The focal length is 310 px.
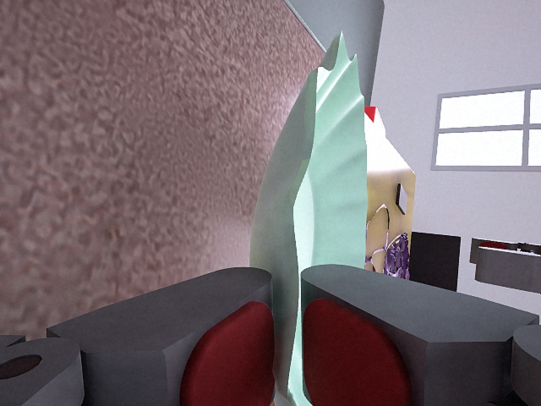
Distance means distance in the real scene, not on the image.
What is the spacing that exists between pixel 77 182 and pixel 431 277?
192.6cm

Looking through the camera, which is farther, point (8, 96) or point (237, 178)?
point (237, 178)

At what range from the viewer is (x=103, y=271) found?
14.4 cm

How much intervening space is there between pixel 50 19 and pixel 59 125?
0.040 m

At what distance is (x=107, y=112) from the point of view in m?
0.141

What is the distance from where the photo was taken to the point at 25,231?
11.7 cm

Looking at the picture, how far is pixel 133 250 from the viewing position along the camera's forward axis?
6.18 inches

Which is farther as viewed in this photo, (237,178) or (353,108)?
(237,178)

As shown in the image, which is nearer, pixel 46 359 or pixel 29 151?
pixel 46 359

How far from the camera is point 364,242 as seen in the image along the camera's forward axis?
9.59 inches

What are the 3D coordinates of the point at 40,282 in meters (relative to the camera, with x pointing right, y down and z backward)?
(-0.091, 0.032, -0.123)

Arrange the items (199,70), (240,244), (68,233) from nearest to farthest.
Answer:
(68,233) → (199,70) → (240,244)

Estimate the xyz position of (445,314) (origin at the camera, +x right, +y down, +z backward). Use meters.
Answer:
(0.035, 0.022, -0.062)

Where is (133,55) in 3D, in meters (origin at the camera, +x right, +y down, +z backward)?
(-0.066, -0.071, -0.150)

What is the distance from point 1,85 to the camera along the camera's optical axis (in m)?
0.108

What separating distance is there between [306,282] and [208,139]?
0.139 metres

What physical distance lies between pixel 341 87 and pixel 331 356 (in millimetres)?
138

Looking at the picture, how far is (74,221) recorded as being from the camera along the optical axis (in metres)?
0.132

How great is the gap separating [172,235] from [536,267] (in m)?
0.324

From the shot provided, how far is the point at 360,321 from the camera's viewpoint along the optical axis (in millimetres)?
63

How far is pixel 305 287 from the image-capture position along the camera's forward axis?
0.082 m

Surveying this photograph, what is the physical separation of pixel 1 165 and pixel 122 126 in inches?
2.00

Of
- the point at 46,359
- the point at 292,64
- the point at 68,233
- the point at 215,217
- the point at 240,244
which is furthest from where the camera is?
the point at 292,64
